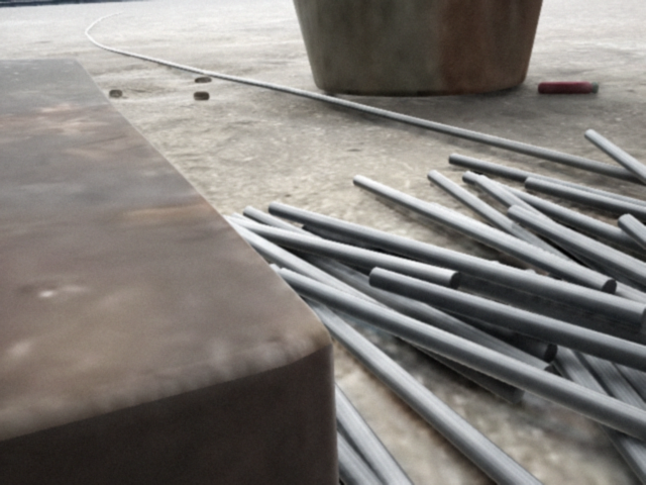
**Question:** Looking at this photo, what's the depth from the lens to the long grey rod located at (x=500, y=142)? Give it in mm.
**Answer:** The long grey rod located at (x=500, y=142) sits about 354 mm away.

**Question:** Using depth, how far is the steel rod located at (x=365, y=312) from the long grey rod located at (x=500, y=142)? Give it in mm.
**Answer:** 219 mm

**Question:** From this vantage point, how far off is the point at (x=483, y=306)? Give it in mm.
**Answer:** It's roughly 161 mm from the lens.

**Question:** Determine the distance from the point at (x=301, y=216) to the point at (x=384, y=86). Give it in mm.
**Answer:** Straight line: 302 mm.

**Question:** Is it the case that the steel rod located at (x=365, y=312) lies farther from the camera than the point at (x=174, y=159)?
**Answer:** No.

